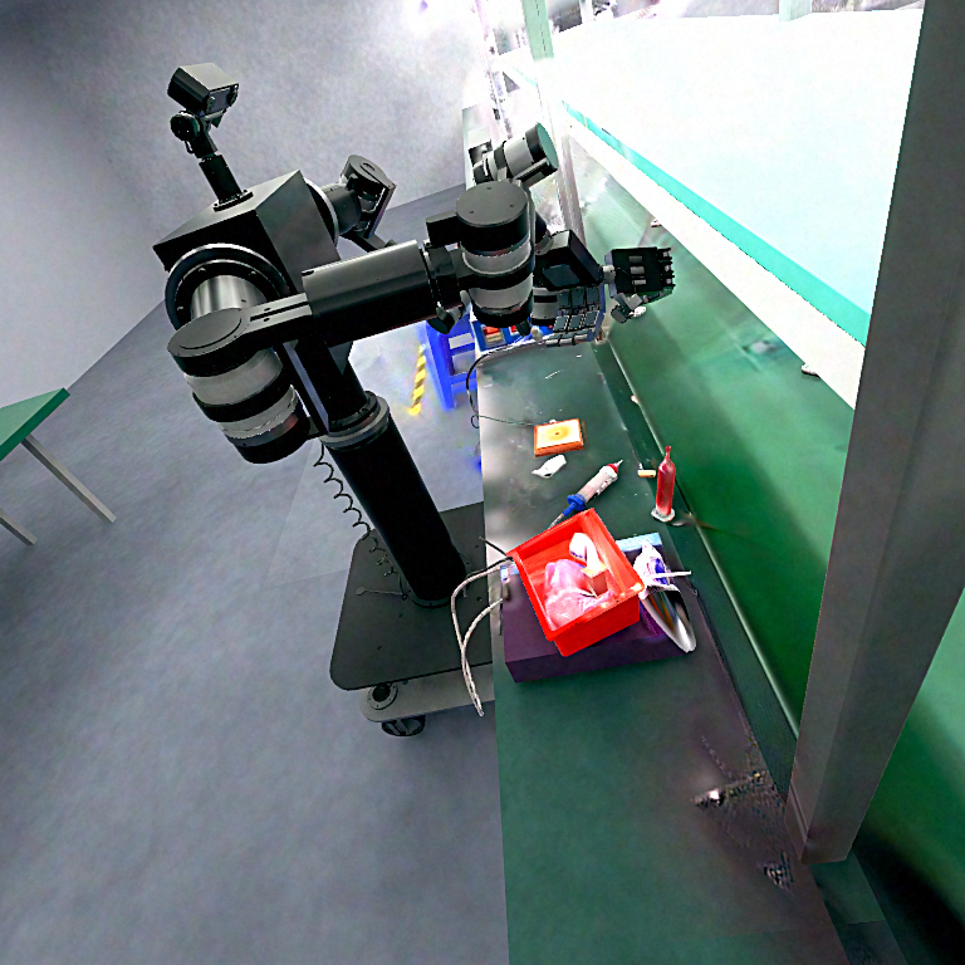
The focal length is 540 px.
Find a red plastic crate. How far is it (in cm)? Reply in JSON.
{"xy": [532, 552], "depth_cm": 87.7}
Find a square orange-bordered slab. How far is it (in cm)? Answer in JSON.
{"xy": [563, 432], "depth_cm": 118.4}
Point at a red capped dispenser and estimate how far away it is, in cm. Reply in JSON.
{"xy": [660, 514], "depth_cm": 94.2}
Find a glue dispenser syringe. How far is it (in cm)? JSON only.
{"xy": [589, 494], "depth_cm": 101.7}
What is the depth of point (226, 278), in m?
0.728
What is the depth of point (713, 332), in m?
1.349
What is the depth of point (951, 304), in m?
0.175
